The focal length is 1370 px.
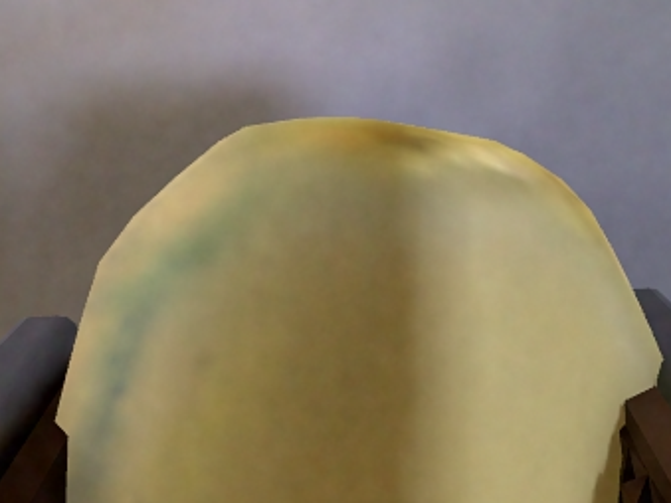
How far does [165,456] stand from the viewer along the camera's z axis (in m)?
0.063

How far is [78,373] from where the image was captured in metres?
0.070

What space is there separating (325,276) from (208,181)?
0.034 ft

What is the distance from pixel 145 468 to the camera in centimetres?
6.4

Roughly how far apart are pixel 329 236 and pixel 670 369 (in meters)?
0.020

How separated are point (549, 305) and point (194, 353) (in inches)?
0.65

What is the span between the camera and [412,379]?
61 mm

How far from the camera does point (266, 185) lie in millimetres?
65

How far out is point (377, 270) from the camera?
6.1cm

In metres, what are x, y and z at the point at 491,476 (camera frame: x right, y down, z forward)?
(0.007, 0.010, 0.063)

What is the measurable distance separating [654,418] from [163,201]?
0.086ft

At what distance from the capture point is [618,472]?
0.220 ft

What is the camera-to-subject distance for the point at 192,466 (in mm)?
62

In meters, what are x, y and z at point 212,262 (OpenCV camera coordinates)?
(-0.006, 0.000, 0.063)

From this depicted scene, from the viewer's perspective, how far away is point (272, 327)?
0.200 ft

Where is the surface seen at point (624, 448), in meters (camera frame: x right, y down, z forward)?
(0.014, 0.009, 0.066)
